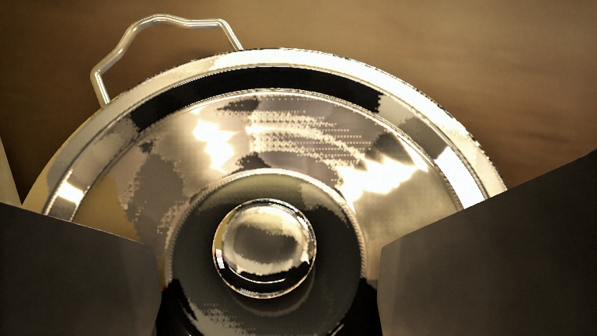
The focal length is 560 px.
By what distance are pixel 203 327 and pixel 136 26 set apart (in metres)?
0.08

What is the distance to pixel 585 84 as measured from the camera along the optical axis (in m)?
0.16

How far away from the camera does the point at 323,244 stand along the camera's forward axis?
0.339ft

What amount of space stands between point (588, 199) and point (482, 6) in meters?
0.15

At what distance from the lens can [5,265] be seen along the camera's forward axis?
49 millimetres

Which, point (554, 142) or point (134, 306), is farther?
point (554, 142)

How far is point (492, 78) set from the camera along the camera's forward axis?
159 mm

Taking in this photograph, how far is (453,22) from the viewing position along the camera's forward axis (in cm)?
16.9

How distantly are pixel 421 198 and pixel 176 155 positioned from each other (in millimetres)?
50

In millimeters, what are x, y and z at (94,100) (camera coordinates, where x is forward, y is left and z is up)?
(157, 57, 19)

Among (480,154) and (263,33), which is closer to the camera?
(480,154)

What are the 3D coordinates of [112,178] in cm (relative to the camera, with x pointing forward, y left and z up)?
(11.4, 3.8, -0.2)

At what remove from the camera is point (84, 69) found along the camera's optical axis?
0.532 ft

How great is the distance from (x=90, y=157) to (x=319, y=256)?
0.167 feet

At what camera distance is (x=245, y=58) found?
123 millimetres

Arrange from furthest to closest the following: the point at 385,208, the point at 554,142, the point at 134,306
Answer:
the point at 554,142 → the point at 385,208 → the point at 134,306

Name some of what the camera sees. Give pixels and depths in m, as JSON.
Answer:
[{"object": "silver metal pot", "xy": [197, 22], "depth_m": 0.137}]

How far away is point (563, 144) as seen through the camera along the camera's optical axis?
150 mm
